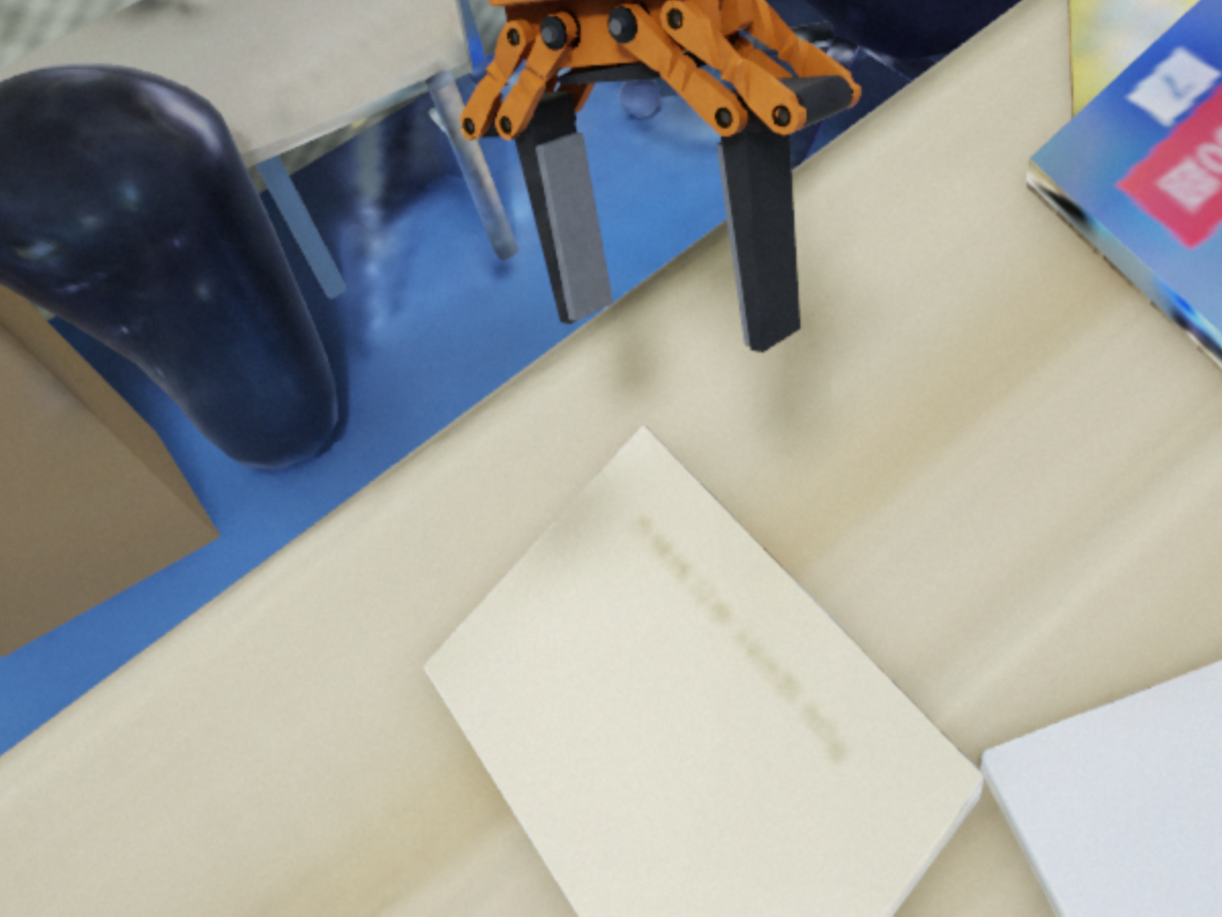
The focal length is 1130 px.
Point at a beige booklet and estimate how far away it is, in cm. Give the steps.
Location: (681, 738)
Edge pixels: (554, 877), (826, 613)
Size in pixels = √((826 - 554)² + (877 - 613)²) = 379 px
Real size ≈ 13.3 cm
Depth = focal length × real size / size in pixels = 1130 × 13.3 / 379 = 39.7 cm
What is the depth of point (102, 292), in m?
1.108
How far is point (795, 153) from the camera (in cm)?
140.3
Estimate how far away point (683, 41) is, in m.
0.312
